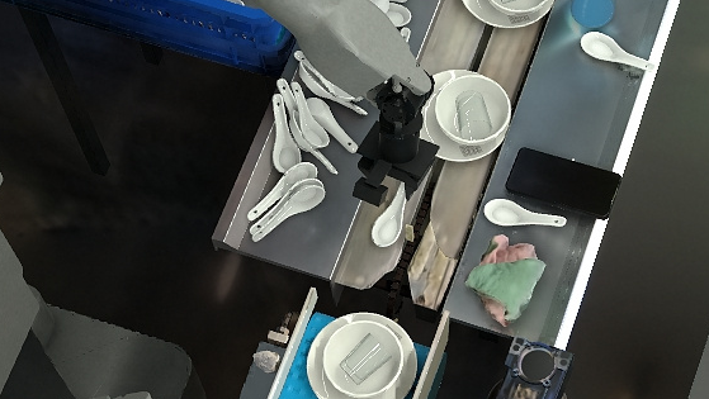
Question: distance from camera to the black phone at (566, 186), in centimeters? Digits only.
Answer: 261

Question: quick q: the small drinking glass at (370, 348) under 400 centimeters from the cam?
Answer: yes

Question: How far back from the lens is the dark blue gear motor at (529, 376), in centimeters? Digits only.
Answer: 248

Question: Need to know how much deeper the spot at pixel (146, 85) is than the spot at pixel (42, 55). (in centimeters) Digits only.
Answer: 53

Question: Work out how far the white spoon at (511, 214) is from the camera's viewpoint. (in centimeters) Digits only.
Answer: 262

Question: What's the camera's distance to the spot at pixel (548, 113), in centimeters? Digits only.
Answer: 269

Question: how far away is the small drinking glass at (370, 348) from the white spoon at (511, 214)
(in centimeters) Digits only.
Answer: 32

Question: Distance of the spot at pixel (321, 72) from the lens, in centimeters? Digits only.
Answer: 240

